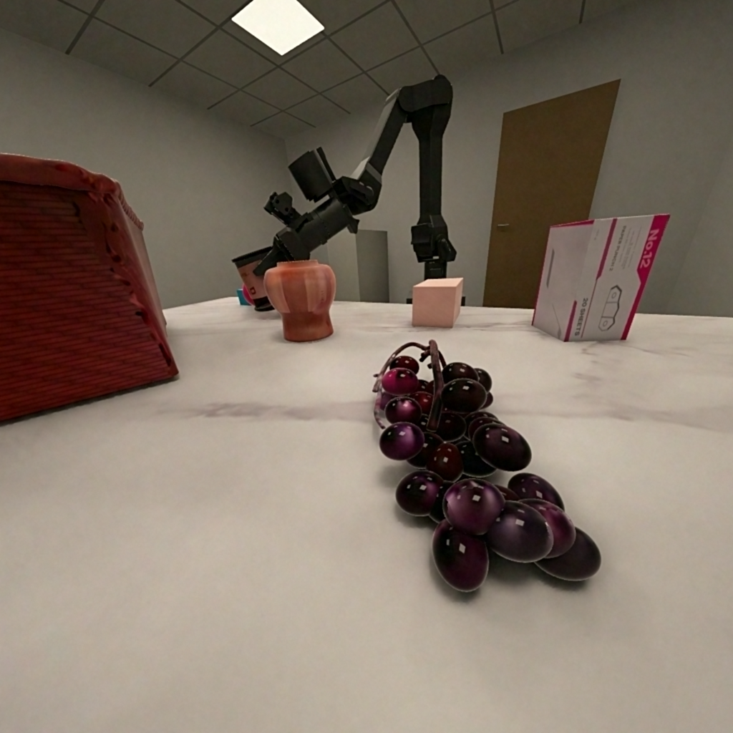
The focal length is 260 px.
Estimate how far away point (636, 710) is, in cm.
6.5
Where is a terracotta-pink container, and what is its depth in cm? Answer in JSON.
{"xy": [297, 286], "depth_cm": 32.1}
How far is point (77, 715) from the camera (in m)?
0.07
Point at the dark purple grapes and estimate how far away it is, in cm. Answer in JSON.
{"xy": [485, 509], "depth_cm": 8.6}
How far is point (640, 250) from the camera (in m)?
0.26
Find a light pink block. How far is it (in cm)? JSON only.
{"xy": [428, 308], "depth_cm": 38.1}
